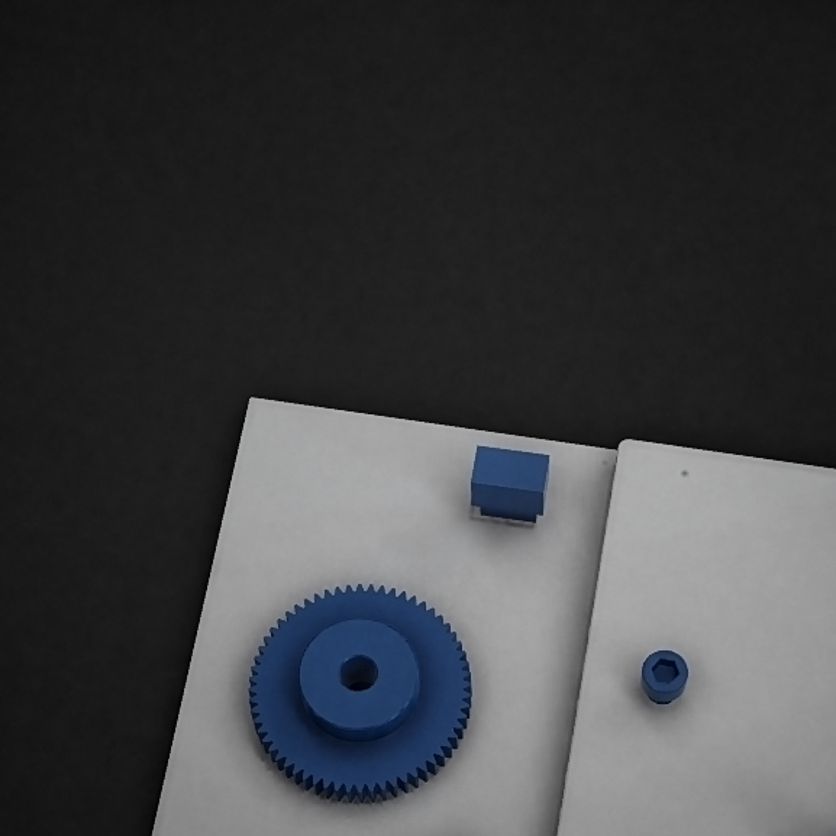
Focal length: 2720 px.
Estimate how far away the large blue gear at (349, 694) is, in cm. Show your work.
Physical size ≈ 6.2 cm
Edges: (250, 709), (470, 678)
Apparent size = √((470 - 250)² + (709 - 678)²) = 222 px
Depth = focal length · physical size / apparent size = 2720 · 6.2 / 222 = 76.0 cm
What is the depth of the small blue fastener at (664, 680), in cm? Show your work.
Physical size ≈ 1.5 cm
Edges: (664, 650), (664, 703)
Apparent size = 703 - 650 = 53 px
Depth = focal length · physical size / apparent size = 2720 · 1.5 / 53 = 77.0 cm
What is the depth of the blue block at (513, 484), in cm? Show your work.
Physical size ≈ 2.3 cm
Edges: (471, 479), (547, 489)
Apparent size = √((547 - 471)² + (489 - 479)²) = 77 px
Depth = focal length · physical size / apparent size = 2720 · 2.3 / 77 = 81.2 cm
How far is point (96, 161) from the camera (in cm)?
86.1
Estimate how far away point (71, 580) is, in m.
0.800
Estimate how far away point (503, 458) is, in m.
0.778
